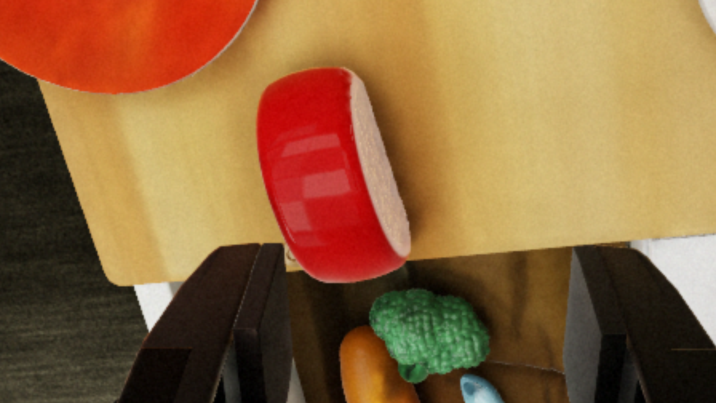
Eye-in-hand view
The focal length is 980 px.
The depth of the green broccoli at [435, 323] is 37.8 cm.
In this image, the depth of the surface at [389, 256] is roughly 24.9 cm.
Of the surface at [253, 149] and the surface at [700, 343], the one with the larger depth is the surface at [253, 149].
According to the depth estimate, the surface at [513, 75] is 24.8 cm from the camera.
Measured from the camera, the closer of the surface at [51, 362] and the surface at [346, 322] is the surface at [346, 322].
